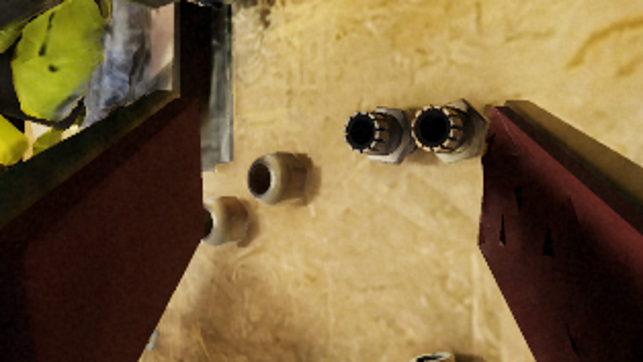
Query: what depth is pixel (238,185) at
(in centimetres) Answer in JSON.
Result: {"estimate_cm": 34.2}
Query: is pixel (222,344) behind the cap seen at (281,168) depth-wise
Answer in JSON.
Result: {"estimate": true}
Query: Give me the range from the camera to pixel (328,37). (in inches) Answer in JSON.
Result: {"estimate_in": 11.7}
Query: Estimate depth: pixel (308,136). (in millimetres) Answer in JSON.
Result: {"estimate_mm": 307}
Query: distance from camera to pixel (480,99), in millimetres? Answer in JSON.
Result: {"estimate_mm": 244}
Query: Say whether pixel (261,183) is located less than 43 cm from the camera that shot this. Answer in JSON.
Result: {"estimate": true}
